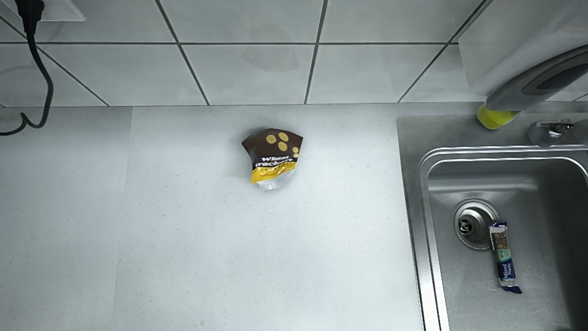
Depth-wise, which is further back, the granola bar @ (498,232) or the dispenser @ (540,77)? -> granola bar
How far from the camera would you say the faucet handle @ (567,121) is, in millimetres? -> 589
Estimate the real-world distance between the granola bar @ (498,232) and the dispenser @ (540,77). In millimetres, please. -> 480
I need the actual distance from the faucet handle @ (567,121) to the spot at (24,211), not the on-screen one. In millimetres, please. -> 1048
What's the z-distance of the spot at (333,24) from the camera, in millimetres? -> 409
